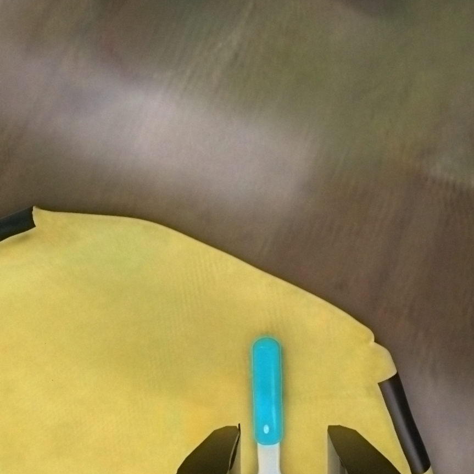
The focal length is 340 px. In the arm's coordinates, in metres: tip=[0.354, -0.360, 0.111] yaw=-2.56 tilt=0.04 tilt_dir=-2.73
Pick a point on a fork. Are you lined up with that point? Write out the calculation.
Fork: at (268, 433)
Where the gripper would land: (282, 424)
Offset right in the picture ~ -0.007 m
Offset up in the picture ~ -0.003 m
Picture right, in the arm's axes = (cos(yaw), sin(yaw)) = (cos(-2.56), sin(-2.56)) = (-0.836, -0.549)
Picture up, in the arm's axes = (-sin(yaw), cos(yaw)) = (0.549, -0.836)
Move = offset right * picture right + offset up * picture up = -0.007 * (-0.836, -0.549) + (-0.003) * (0.549, -0.836) = (0.004, 0.006) m
New position = tip + move = (0.354, -0.360) + (0.004, 0.006) = (0.358, -0.354) m
Distance to move = sqrt(0.004**2 + 0.006**2) = 0.007 m
Lined up (within 0.02 m)? 0.007 < 0.02, so yes
